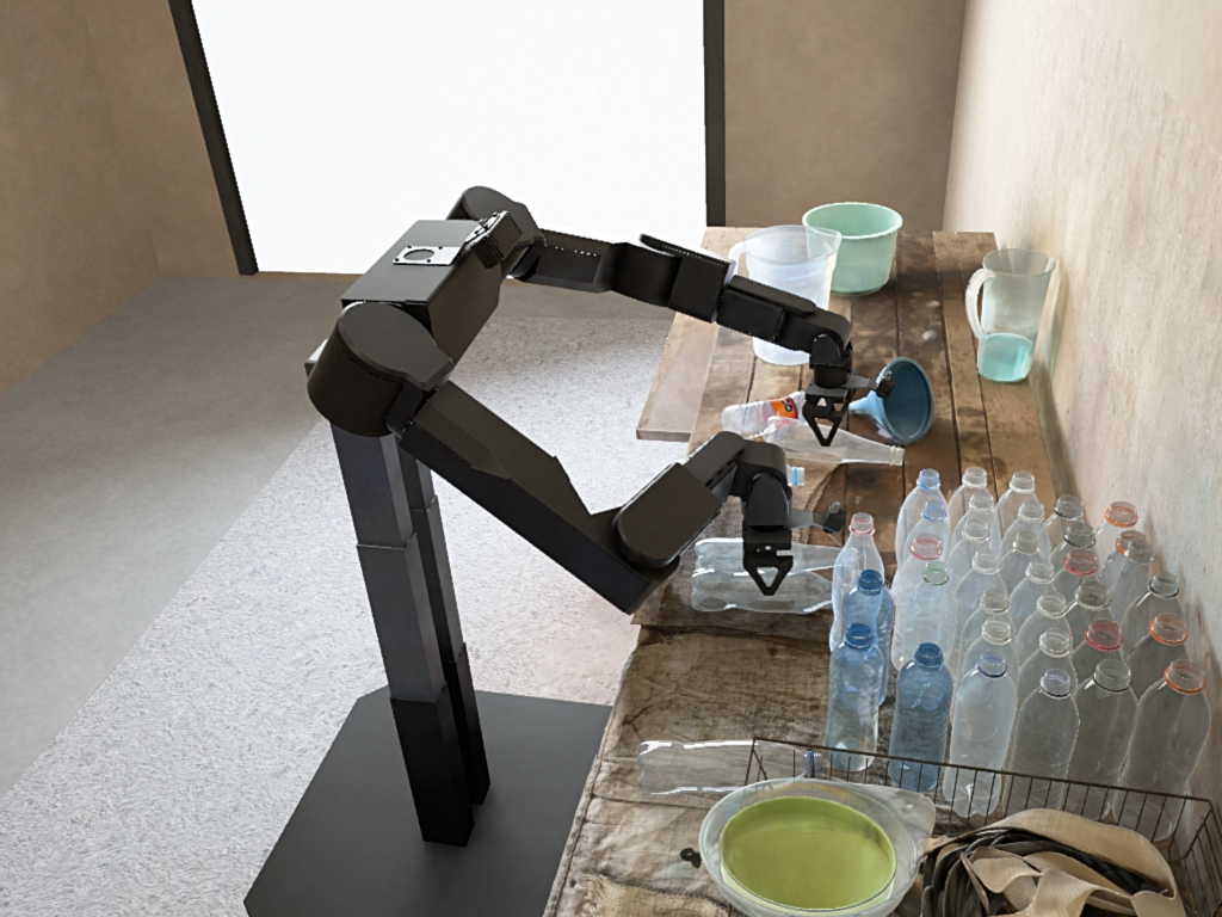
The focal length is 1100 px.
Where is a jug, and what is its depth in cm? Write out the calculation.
Location: (1004, 300)
Opposite edges: (987, 377), (1018, 248)
Span in pixels = sqrt((1018 - 987)**2 + (377 - 248)**2) = 133 px
Actual span ~ 24.7 cm
Distance from the camera = focal length * actual span / span in pixels = 1100 * 24.7 / 133 = 204.3 cm
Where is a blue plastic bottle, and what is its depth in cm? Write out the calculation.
Location: (921, 684)
Opposite edges: (896, 697), (950, 704)
Span in pixels = sqrt((950 - 896)**2 + (704 - 697)**2) = 54 px
Actual span ~ 5.9 cm
Distance from the camera = focal length * actual span / span in pixels = 1100 * 5.9 / 54 = 120.2 cm
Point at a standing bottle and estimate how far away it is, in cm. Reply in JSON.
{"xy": [1186, 728], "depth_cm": 112.5}
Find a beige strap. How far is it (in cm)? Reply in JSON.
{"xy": [1051, 885], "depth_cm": 92.1}
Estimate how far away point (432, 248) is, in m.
1.412
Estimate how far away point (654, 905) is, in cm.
119.4
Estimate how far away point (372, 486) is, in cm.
153.6
